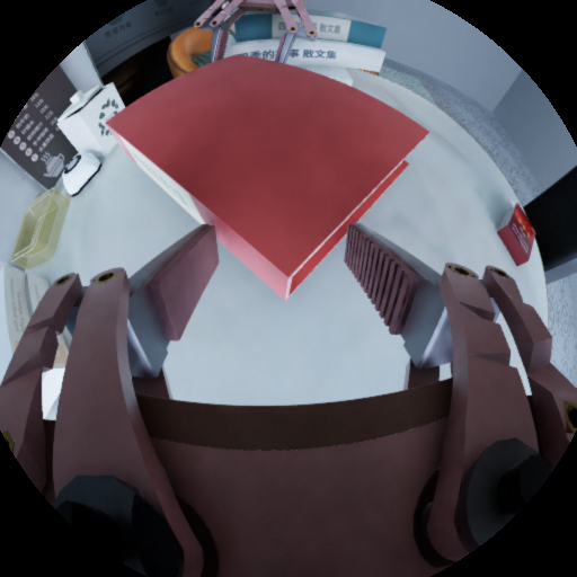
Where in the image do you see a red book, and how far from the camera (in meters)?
(230, 115), 0.100 meters

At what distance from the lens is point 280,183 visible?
8.6cm

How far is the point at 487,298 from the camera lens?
3.0cm

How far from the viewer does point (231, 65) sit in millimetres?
126

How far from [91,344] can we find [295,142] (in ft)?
0.369

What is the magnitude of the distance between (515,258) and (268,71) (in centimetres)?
33.7

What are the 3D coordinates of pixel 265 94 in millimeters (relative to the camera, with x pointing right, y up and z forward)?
(-16, 131, 108)

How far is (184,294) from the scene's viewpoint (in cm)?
6.2

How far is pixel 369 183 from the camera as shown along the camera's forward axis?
0.089m

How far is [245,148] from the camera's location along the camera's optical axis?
0.091 meters

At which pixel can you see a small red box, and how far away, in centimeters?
(511,234), 16.4 centimeters

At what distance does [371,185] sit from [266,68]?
0.521ft

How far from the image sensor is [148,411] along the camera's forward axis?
0.018 metres

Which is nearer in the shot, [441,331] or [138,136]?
[441,331]

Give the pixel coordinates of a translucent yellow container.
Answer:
(50, 233)

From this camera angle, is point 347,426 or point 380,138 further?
point 380,138

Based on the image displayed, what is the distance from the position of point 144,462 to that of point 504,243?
13.19 inches

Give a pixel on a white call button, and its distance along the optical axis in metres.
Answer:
[82,169], 0.162 metres

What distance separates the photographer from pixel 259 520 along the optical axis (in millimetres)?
10

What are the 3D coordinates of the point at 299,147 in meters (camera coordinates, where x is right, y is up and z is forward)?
(0.005, 0.069, 0.093)

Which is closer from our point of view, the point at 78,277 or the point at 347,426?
the point at 347,426
